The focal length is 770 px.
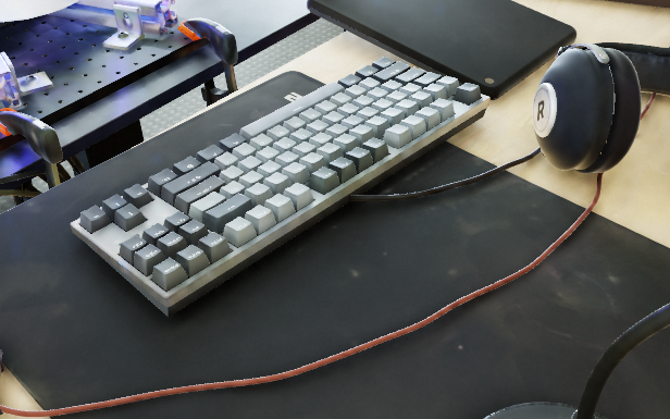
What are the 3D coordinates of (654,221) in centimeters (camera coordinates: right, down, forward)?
(25.0, 0.9, 60.5)

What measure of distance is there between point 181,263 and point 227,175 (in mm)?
106

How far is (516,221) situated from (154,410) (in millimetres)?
309

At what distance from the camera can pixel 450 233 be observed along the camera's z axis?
23.34 inches

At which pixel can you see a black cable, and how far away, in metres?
(503, 169), 0.648 metres

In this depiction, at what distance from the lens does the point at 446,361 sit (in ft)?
1.623

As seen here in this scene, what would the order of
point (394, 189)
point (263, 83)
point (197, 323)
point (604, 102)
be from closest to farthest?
point (197, 323) < point (604, 102) < point (394, 189) < point (263, 83)

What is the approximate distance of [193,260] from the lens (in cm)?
51.9

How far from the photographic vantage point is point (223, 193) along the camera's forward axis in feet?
1.935

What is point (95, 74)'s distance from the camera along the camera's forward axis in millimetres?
841

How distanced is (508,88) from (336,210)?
0.250 meters

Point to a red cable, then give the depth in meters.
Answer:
(308,368), 0.485 meters

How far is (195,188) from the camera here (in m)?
0.595

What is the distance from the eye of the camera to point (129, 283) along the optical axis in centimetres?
55.6

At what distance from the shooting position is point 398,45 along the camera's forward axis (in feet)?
2.589

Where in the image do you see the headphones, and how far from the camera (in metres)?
(569, 127), 0.602 metres

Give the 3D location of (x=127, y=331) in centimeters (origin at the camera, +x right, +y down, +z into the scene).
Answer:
(-14.2, 8.3, 51.9)

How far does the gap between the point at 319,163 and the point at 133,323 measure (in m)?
0.192

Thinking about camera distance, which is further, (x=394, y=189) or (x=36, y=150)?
(x=36, y=150)

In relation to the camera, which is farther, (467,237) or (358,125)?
(358,125)
